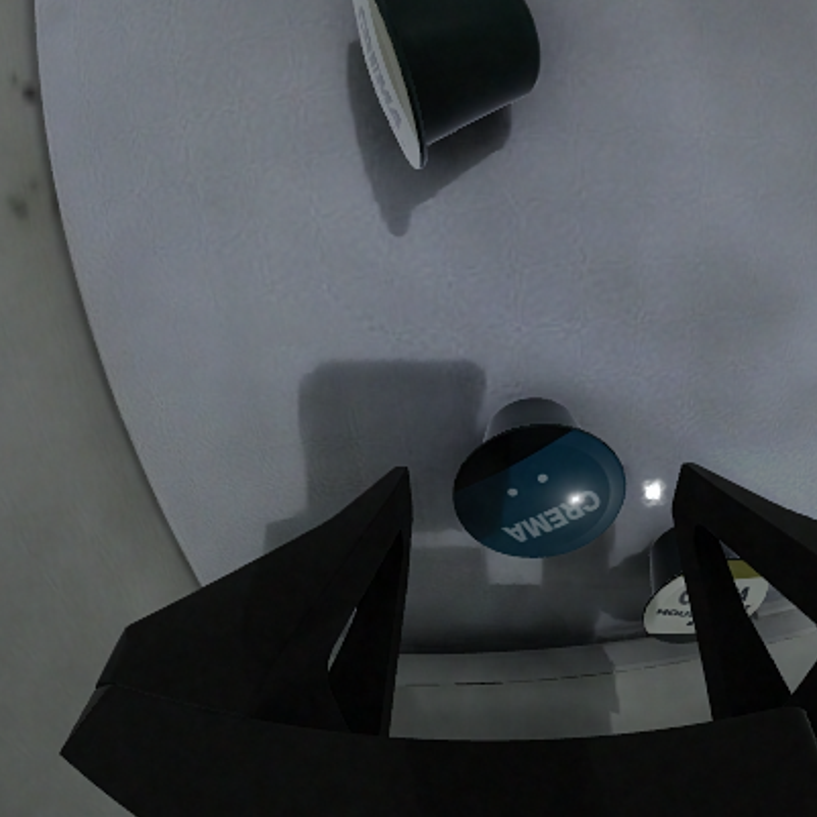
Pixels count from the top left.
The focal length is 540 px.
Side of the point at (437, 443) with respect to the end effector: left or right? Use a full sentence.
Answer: In the photo, the point at (437, 443) is found to the left of the gripper.
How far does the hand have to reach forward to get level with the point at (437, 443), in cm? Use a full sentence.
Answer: The remaining forward travel before the fingers are even with the point at (437, 443) is 2.4 centimeters.
